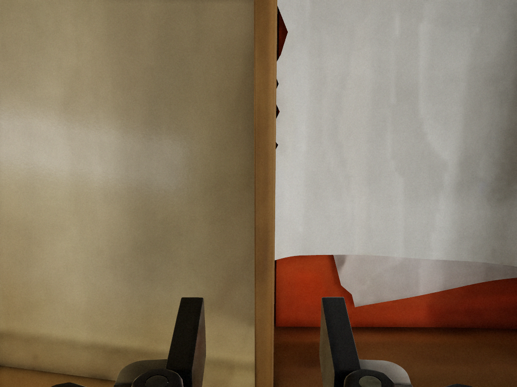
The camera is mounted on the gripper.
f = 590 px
Relative to the hand, does pixel column 379, row 165 fall on the left or right? Answer in JSON.
Answer: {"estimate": "right"}
Relative to the hand, does pixel column 193, row 52 fall on the left or right? Answer in JSON.
Answer: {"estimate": "left"}
Relative to the hand, does pixel column 121, row 63 fall on the left or right? Answer in JSON.
Answer: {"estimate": "left"}
What is the remaining forward travel for the fingers to reach pixel column 193, row 52? (Unit: metres) Answer in JSON.
Answer: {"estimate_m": 0.090}
How far away along the pointing direction is pixel column 379, row 165 from the gripper fingertips? (Unit: metres) Answer in JSON.
Answer: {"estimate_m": 0.079}
How far should I advance the hand so its fingertips are level with pixel column 121, row 63? (Unit: metres) Answer in JSON.
Answer: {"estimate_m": 0.090}
